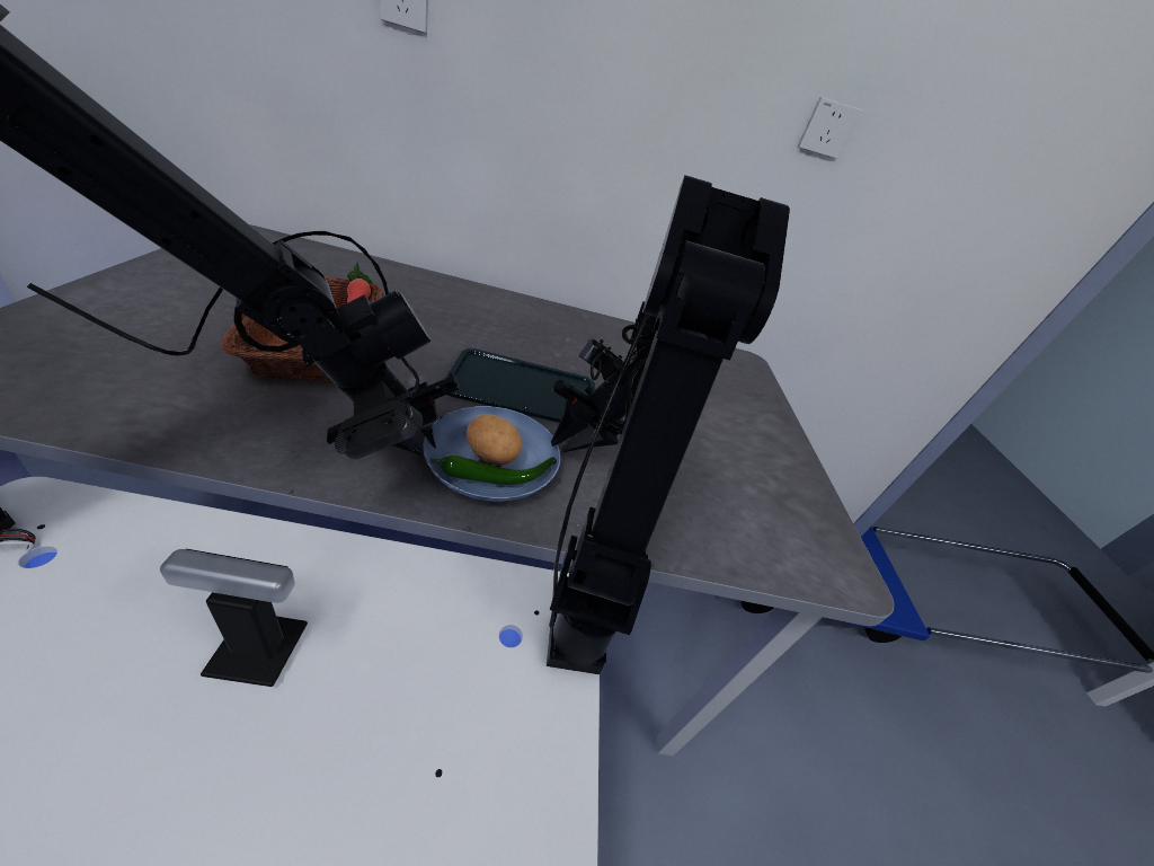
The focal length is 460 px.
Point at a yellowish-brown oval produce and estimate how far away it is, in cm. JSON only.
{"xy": [486, 440], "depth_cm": 62.9}
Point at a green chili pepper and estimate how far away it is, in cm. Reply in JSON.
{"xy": [477, 474], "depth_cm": 61.8}
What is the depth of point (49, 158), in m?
0.30
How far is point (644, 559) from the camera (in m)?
0.40
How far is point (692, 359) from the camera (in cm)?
34.1
